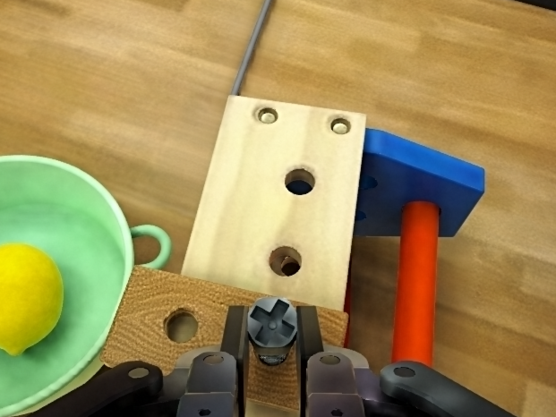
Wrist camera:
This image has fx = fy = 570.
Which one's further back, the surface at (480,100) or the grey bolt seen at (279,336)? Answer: The surface at (480,100).
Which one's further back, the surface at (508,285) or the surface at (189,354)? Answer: The surface at (508,285).
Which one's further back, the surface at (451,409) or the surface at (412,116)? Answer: The surface at (412,116).
